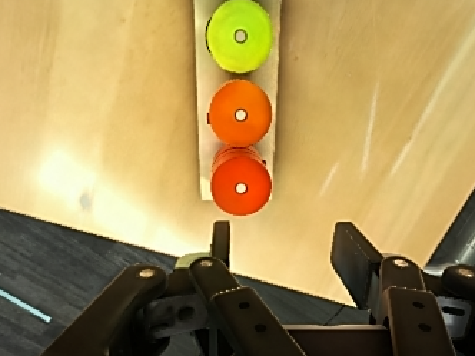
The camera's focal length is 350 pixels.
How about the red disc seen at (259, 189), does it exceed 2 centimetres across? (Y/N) Y
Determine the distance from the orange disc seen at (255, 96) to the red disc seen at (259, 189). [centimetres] approximately 5.3 centimetres
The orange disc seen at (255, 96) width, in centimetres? approximately 3.6 centimetres
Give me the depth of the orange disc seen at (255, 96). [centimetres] approximately 20.0 centimetres
